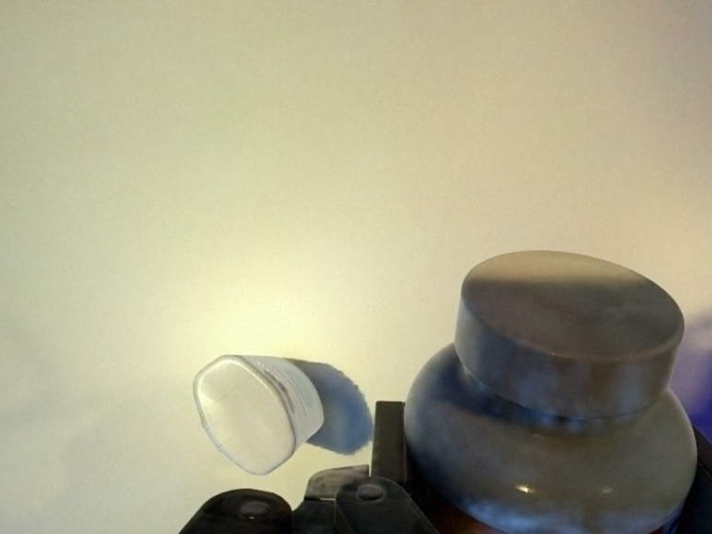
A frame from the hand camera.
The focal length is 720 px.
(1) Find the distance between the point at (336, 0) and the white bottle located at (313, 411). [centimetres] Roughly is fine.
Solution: 23 cm
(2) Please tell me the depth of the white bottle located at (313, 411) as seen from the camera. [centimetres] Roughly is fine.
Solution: 34 cm
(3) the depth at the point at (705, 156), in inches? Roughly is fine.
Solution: 16 in
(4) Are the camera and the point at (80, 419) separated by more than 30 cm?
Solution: yes
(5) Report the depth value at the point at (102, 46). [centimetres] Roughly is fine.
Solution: 42 cm
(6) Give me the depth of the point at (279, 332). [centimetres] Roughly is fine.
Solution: 39 cm
